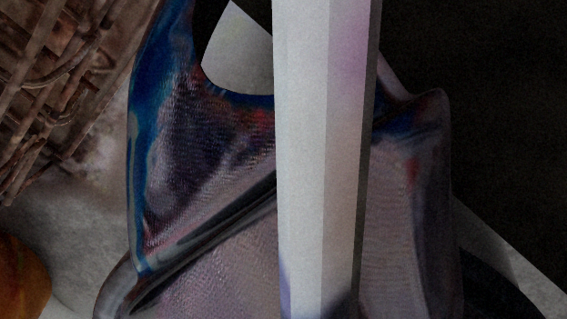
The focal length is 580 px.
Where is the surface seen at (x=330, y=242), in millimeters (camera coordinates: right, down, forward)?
(5, 9, 64)

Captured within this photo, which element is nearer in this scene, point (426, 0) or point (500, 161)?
point (426, 0)

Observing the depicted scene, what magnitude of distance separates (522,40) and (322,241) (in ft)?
0.843

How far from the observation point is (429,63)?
30.3cm

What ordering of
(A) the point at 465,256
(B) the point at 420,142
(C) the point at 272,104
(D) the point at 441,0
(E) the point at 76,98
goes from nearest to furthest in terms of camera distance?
(B) the point at 420,142 → (C) the point at 272,104 → (D) the point at 441,0 → (A) the point at 465,256 → (E) the point at 76,98

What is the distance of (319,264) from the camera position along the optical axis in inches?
2.60

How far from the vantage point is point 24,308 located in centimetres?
76.0

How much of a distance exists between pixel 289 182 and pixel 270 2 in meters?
0.261

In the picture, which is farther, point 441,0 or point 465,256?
point 465,256

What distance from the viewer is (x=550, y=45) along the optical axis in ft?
0.925

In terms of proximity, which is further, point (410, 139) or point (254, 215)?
point (254, 215)

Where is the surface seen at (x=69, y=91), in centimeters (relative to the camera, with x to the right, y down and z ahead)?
(-17.6, -5.6, 48.4)

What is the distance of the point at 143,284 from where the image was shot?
297 mm

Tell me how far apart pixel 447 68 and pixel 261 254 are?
14.0 centimetres

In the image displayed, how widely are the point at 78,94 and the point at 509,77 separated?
408 mm

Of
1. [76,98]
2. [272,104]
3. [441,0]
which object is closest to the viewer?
[272,104]

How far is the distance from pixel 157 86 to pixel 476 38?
158 mm

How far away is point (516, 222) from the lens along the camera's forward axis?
1.117 ft

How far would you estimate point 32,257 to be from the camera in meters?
0.791

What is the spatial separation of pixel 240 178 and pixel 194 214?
0.102 ft

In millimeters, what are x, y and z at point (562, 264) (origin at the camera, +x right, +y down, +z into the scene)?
(171, 64, 348)

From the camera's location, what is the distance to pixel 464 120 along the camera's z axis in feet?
1.032

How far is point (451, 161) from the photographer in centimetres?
33.0
